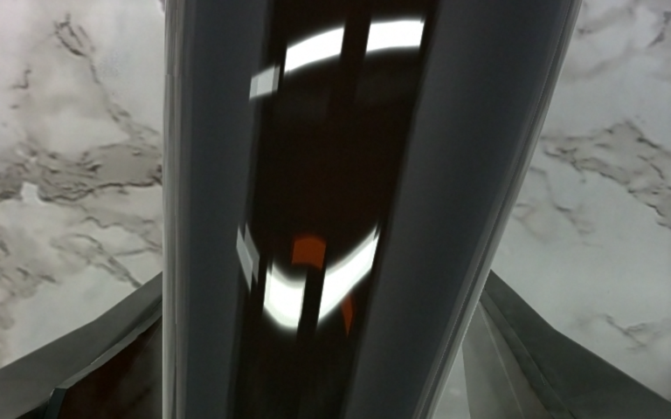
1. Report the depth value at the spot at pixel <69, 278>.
22.7 centimeters
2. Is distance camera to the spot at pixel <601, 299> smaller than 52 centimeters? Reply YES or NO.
YES
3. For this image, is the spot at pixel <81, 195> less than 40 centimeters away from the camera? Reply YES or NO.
YES
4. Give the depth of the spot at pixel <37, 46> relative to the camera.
21.7 centimeters
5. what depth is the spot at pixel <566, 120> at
21.5 centimeters
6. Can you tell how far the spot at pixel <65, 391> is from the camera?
8.2 centimeters
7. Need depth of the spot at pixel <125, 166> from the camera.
22.1 centimeters
